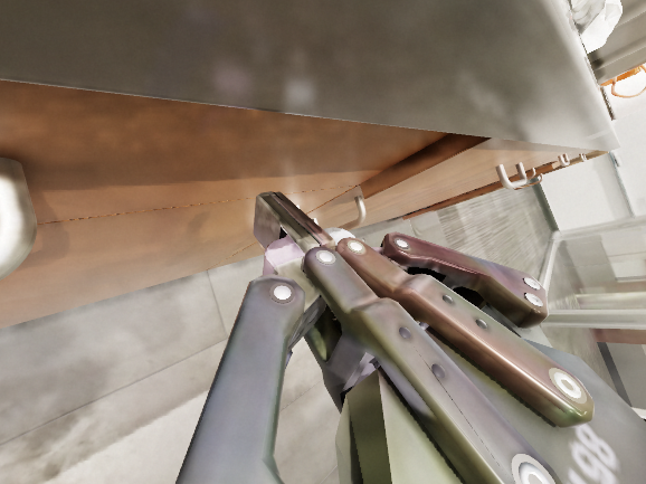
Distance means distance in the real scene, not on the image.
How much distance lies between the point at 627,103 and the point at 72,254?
62.66 inches

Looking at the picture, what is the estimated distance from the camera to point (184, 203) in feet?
0.488

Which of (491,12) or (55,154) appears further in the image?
(55,154)

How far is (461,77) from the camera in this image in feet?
0.197

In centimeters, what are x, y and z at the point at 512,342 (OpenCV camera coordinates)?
(4.4, 2.3, 5.8)

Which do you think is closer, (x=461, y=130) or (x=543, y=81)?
(x=543, y=81)

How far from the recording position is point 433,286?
0.068 meters

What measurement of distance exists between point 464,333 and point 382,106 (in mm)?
58

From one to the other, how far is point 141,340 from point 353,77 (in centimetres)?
89.4

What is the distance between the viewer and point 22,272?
0.608 ft

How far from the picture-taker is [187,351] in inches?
30.78

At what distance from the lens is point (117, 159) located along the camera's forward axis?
0.285 feet

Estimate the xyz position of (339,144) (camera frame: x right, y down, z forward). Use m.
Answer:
(0.009, -0.051, 0.132)

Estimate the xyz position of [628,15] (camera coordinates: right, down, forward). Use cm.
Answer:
(39.2, -29.1, 31.0)

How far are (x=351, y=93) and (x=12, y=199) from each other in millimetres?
90

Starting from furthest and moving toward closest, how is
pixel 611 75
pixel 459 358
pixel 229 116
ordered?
1. pixel 611 75
2. pixel 229 116
3. pixel 459 358

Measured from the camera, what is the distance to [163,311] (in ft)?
2.524

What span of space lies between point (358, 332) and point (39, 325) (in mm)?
893

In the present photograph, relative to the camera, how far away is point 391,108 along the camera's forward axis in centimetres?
6.5

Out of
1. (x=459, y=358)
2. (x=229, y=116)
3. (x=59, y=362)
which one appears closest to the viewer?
(x=459, y=358)

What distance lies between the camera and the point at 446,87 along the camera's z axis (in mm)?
63

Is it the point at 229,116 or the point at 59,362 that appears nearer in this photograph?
the point at 229,116

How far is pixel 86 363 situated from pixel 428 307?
89.2 centimetres
